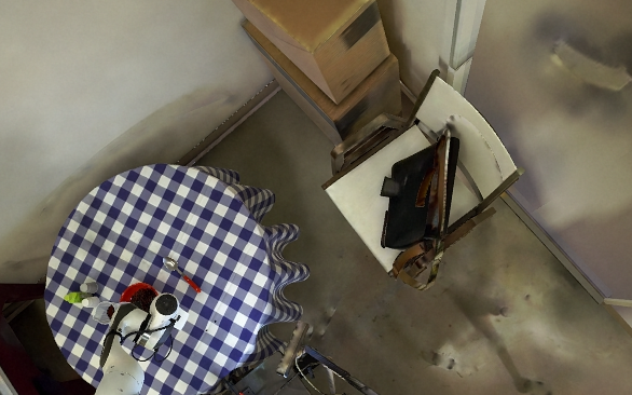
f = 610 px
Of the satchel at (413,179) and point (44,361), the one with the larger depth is point (44,361).
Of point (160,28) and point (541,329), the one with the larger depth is point (541,329).
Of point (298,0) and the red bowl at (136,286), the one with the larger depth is the red bowl at (136,286).
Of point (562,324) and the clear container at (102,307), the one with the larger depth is point (562,324).
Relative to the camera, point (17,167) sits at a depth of 2.20m.
